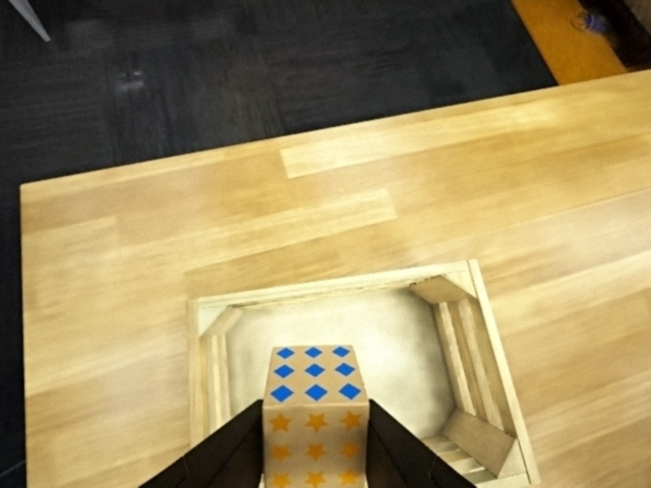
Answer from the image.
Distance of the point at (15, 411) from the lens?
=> 772 mm
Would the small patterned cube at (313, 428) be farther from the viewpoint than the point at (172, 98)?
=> Nope
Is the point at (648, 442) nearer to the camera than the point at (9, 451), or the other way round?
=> The point at (648, 442)
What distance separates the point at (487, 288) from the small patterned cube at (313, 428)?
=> 195 mm
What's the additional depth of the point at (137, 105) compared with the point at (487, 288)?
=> 825 mm
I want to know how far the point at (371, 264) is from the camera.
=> 221 mm
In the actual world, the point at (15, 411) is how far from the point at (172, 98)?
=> 1067 mm
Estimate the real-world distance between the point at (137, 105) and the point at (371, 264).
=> 1215 mm
